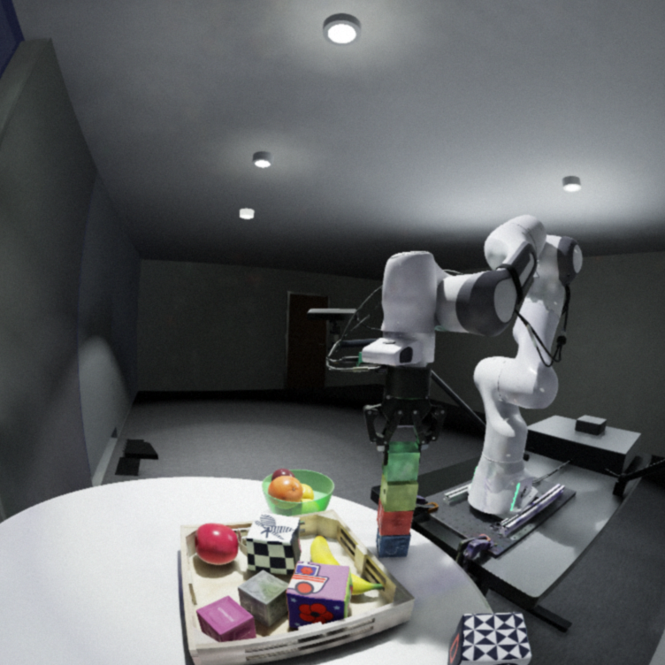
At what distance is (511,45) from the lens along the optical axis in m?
0.81

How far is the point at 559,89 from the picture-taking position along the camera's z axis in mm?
974

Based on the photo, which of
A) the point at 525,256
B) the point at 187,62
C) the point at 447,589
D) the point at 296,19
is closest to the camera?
the point at 447,589

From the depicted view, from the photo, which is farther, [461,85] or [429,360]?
[461,85]

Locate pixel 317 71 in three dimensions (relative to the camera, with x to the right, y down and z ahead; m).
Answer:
(-0.069, -1.173, 1.160)

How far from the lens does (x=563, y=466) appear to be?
946 millimetres

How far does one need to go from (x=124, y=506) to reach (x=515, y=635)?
756mm

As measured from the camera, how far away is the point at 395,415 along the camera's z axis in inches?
20.05

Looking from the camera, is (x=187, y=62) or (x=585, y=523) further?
(x=187, y=62)

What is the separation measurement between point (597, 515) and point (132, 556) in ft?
3.69

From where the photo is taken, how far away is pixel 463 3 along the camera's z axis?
670mm

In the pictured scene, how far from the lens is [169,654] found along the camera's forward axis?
9.27 inches

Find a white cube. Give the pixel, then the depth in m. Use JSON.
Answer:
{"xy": [280, 538], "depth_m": 0.448}

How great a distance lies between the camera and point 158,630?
0.894ft

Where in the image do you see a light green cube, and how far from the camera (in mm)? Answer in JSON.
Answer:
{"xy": [393, 493], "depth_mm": 502}

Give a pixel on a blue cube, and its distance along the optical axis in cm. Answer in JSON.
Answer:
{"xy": [401, 545], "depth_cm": 50.2}

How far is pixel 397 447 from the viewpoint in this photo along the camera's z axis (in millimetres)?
538

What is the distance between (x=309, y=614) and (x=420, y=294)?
0.48m

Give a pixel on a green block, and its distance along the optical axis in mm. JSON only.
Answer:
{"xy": [401, 459], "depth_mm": 508}

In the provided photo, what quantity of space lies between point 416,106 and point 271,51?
778mm

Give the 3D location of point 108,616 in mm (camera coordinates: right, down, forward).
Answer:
(-316, 400, 262)
